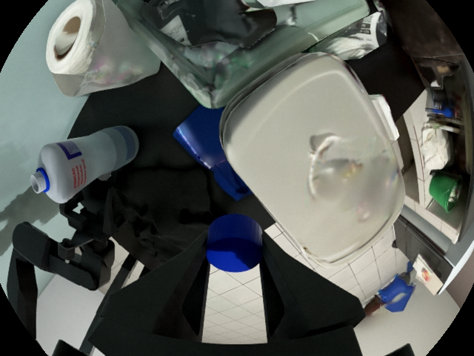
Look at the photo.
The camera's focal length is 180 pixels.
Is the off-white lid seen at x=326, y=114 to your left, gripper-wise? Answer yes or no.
No

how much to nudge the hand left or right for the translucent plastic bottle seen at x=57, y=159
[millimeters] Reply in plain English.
To be in line with the translucent plastic bottle seen at x=57, y=159, the fingertips should slide 212 millimeters left.

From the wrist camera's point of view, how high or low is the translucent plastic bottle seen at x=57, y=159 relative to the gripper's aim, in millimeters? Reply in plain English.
In the wrist view, the vertical jog that puts the tool tip in line with the translucent plastic bottle seen at x=57, y=159 is 44 millimeters up.

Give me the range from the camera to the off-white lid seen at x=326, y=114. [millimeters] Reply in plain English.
The distance from the camera to the off-white lid seen at x=326, y=114 is 134 millimeters.

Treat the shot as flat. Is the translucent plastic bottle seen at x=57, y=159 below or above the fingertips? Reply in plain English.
The translucent plastic bottle seen at x=57, y=159 appears above the fingertips in the shot.

